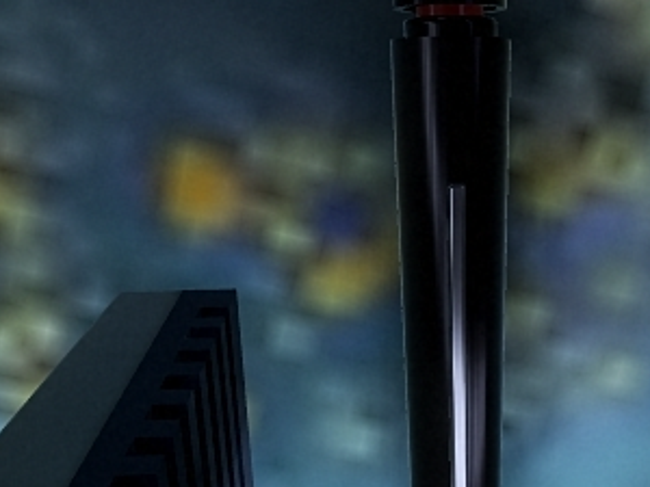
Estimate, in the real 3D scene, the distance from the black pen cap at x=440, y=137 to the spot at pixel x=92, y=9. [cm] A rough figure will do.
4 cm.

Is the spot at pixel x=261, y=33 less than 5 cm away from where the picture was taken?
No.

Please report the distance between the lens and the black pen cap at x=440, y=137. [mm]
97 mm.

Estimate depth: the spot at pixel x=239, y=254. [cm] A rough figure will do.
11 cm.

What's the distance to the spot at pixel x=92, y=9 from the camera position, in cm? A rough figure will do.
11 cm.

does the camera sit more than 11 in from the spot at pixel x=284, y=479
No.

